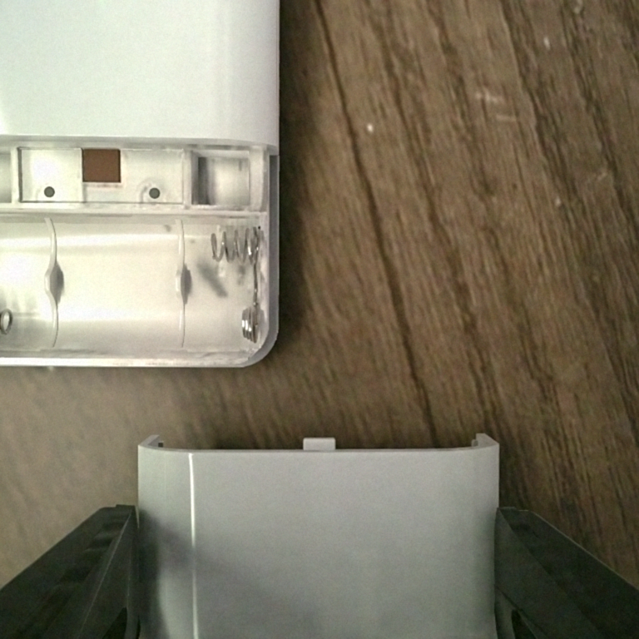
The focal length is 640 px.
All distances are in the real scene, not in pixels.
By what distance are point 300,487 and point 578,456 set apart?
2.32 inches

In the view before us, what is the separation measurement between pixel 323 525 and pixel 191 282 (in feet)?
0.148

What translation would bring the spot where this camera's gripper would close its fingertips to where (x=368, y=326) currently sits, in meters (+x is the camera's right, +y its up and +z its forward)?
(0.009, 0.033, 0.021)

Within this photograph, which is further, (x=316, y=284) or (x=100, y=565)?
(x=316, y=284)

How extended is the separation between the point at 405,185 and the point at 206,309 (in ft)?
0.136

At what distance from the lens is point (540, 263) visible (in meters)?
0.117

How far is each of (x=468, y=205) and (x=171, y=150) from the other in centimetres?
5.3

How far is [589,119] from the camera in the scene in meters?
0.115

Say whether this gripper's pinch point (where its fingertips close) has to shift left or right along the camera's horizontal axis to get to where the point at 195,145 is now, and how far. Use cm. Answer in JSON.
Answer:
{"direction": "left", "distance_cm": 1.9}

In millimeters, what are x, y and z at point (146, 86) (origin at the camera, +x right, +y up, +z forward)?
(-25, 34, 94)

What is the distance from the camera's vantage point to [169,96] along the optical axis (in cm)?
9.4

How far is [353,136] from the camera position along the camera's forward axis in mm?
114

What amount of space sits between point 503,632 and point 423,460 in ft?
0.089

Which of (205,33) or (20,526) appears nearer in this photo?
(205,33)

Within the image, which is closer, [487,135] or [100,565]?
[100,565]

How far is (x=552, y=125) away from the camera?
0.377ft

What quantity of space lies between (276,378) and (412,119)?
0.052 m

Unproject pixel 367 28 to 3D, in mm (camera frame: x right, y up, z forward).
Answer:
(8, 51, 113)

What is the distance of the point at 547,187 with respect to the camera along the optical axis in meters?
0.116

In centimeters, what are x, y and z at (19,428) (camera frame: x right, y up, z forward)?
(-5.5, -2.0, 11.7)

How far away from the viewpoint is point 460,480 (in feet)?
0.300

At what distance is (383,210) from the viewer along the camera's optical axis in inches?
4.55

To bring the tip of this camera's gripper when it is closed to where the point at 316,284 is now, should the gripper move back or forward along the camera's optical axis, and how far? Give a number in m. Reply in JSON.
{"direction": "forward", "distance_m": 0.020}

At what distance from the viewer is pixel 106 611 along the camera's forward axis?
7.9 centimetres

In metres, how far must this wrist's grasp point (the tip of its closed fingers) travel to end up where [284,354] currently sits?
0.036
